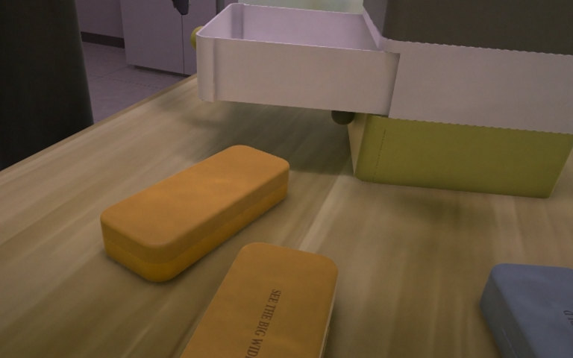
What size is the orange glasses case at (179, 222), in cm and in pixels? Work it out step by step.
Real size ≈ 16.3 cm
Opposite edges: (111, 257), (289, 168)
Size in pixels = √((289 - 111)² + (257 - 168)²) = 199 px
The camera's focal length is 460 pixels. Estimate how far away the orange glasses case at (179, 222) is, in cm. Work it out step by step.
Depth = focal length × real size / size in pixels = 460 × 16.3 / 199 = 37.7 cm
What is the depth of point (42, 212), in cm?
37.9
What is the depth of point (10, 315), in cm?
28.3
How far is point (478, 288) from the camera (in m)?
0.335
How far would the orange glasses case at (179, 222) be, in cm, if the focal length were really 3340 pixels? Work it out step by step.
Depth = focal length × real size / size in pixels = 3340 × 16.3 / 199 = 273.6 cm
